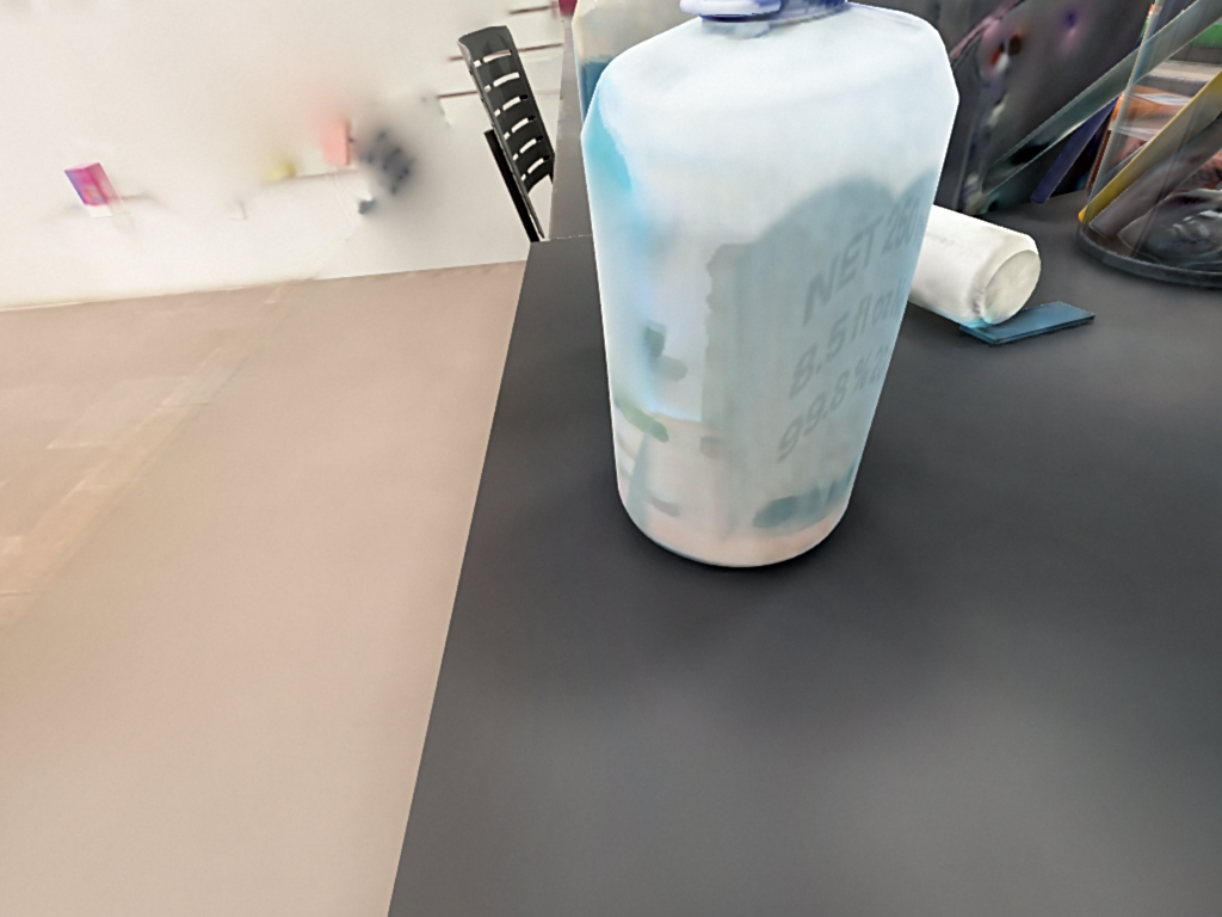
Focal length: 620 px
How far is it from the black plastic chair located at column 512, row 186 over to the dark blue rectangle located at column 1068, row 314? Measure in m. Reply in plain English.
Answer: The dark blue rectangle located at column 1068, row 314 lies at a distance from the black plastic chair located at column 512, row 186 of about 0.838 metres.
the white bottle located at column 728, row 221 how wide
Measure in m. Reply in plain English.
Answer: A gripper closing on the white bottle located at column 728, row 221 needs an opening of about 0.056 metres.
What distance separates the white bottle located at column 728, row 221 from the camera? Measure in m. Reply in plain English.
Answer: The z-distance from the camera to the white bottle located at column 728, row 221 is 0.089 metres.
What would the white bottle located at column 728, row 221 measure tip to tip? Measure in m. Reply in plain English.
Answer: The estimated length of the white bottle located at column 728, row 221 is 0.101 metres.
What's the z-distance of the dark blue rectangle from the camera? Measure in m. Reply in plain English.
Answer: The dark blue rectangle is at a depth of 0.215 metres.
